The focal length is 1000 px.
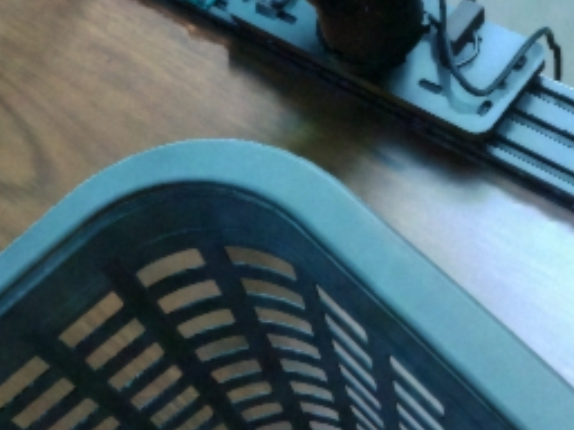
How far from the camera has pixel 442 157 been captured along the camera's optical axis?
635 millimetres

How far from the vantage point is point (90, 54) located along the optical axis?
0.74 m

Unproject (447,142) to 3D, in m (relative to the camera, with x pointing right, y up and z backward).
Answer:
(0.096, 0.045, -0.631)

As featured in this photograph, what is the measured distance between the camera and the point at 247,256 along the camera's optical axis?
63.3 cm

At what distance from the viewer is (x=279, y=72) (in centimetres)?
69.1

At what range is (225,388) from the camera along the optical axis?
0.46 metres

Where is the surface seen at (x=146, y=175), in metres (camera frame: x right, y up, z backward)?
(-0.048, 0.013, -0.338)

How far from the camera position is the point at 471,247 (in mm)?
605

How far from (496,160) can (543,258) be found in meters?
0.06

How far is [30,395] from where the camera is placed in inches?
14.69

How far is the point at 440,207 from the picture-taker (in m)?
0.62

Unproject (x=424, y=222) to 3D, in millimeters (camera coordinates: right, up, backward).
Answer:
(81, -4, -618)

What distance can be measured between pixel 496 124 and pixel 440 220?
2.59 inches

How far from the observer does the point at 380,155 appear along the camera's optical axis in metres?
0.65

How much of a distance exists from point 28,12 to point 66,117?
0.377 feet
